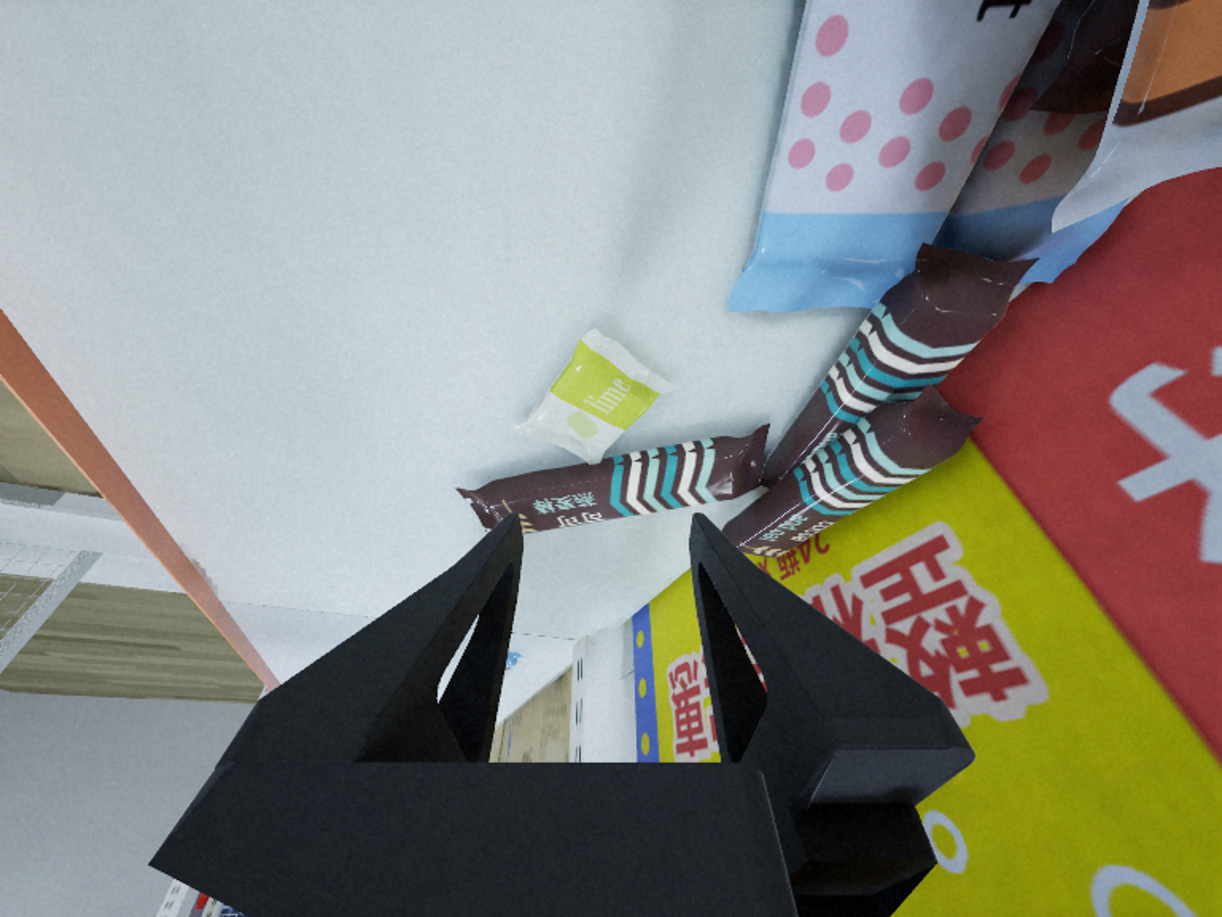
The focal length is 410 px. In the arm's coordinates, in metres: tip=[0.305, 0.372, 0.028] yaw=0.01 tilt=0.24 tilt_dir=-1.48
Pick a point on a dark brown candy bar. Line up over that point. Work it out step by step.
Dark brown candy bar: at (618, 476)
Where the gripper would land: (604, 420)
Gap right in the image ~ 0.006 m
Gap up in the image ~ -0.028 m
Image right, in the arm's axes = (cos(yaw), sin(yaw)) = (cos(0.01), sin(0.01)) = (1.000, 0.010)
Image up, in the arm's axes = (-sin(yaw), cos(yaw)) = (-0.010, 1.000)
Move = gap right * image right + gap up * image up = 0.006 * (1.000, 0.010) + (-0.028) * (-0.010, 1.000) = (0.006, -0.028) m
Target = tip + move = (0.305, 0.372) + (0.006, -0.028) = (0.311, 0.344) m
Distance to move = sqrt(0.006**2 + (-0.028)**2) = 0.029 m
Lined up already (within 0.02 m)? 0.029 >= 0.02, so no
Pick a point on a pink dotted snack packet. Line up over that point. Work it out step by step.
Pink dotted snack packet: at (907, 147)
Where the gripper would land: (604, 420)
Gap right in the image ~ 0.070 m
Gap up in the image ~ 0.088 m
Image right, in the arm's axes = (cos(yaw), sin(yaw)) = (cos(0.01), sin(0.01)) = (1.000, 0.010)
Image up, in the arm's axes = (-sin(yaw), cos(yaw)) = (-0.010, 1.000)
Move = gap right * image right + gap up * image up = 0.070 * (1.000, 0.010) + 0.088 * (-0.010, 1.000) = (0.069, 0.089) m
Target = tip + move = (0.305, 0.372) + (0.069, 0.089) = (0.374, 0.461) m
Distance to move = sqrt(0.069**2 + 0.089**2) = 0.113 m
Lined up already (within 0.02 m)? 0.113 >= 0.02, so no
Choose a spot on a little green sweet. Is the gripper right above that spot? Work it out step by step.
Little green sweet: at (565, 416)
Where the gripper would land: (604, 420)
Gap right in the image ~ -0.015 m
Gap up in the image ~ 0.002 m
Image right, in the arm's axes = (cos(yaw), sin(yaw)) = (cos(0.01), sin(0.01)) = (1.000, 0.010)
Image up, in the arm's axes = (-sin(yaw), cos(yaw)) = (-0.010, 1.000)
Move = gap right * image right + gap up * image up = -0.015 * (1.000, 0.010) + 0.002 * (-0.010, 1.000) = (-0.015, 0.002) m
Target = tip + move = (0.305, 0.372) + (-0.015, 0.002) = (0.290, 0.374) m
Distance to move = sqrt((-0.015)**2 + 0.002**2) = 0.015 m
Lined up (within 0.02 m)? 0.015 < 0.02, so yes
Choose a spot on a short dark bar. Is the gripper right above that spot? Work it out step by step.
Short dark bar: at (896, 365)
Where the gripper would land: (604, 420)
Gap right in the image ~ 0.090 m
Gap up in the image ~ 0.035 m
Image right, in the arm's axes = (cos(yaw), sin(yaw)) = (cos(0.01), sin(0.01)) = (1.000, 0.010)
Image up, in the arm's axes = (-sin(yaw), cos(yaw)) = (-0.010, 1.000)
Move = gap right * image right + gap up * image up = 0.090 * (1.000, 0.010) + 0.035 * (-0.010, 1.000) = (0.090, 0.036) m
Target = tip + move = (0.305, 0.372) + (0.090, 0.036) = (0.395, 0.408) m
Distance to move = sqrt(0.090**2 + 0.036**2) = 0.097 m
Lined up (within 0.02 m)? 0.097 >= 0.02, so no
